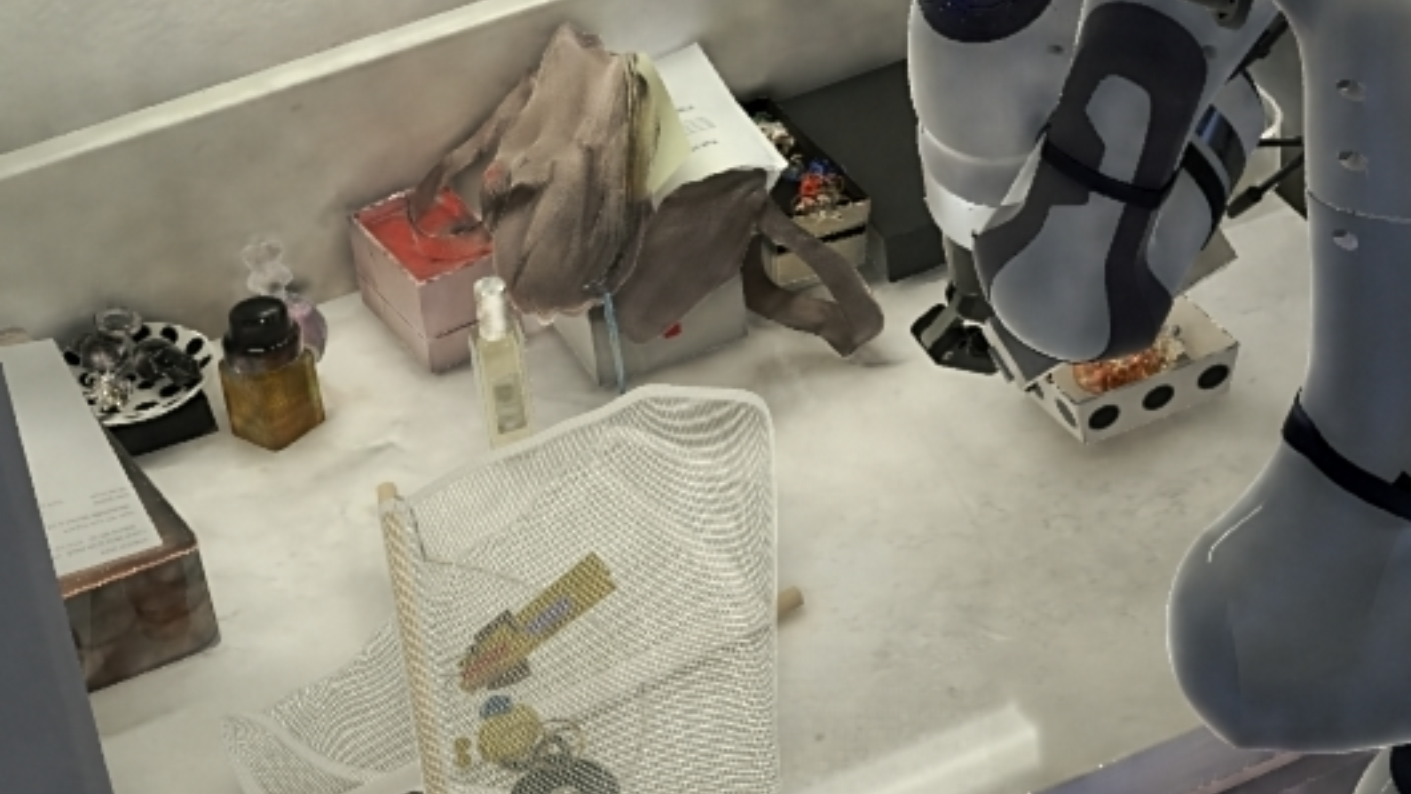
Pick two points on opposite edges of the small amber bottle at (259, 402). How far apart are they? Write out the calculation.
Actual size ≈ 5.4 cm
Edges: (226, 409), (319, 390)
Size in pixels = sqrt((319 - 226)^2 + (409 - 390)^2) = 95 px
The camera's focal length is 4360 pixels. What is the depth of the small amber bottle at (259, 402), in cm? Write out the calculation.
Distance from the camera = focal length * actual size / size in pixels = 4360 * 5.4 / 95 = 247.8 cm
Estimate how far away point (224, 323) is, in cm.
258.9
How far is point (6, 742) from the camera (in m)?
1.79
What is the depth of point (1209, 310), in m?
2.54
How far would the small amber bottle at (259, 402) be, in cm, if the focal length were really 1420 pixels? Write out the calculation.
Distance from the camera = focal length * actual size / size in pixels = 1420 * 5.4 / 95 = 80.7 cm
